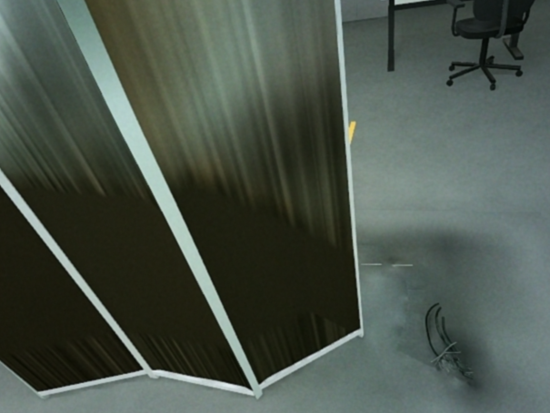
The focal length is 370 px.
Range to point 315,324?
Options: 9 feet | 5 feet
5 feet
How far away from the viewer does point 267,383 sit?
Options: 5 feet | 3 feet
5 feet
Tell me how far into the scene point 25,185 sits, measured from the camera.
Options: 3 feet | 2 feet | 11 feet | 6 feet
3 feet
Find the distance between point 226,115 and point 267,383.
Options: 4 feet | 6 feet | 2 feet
4 feet
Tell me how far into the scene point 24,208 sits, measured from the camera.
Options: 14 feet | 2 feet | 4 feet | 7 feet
4 feet
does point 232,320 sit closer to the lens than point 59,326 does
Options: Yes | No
Yes
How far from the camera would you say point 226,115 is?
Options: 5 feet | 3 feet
3 feet
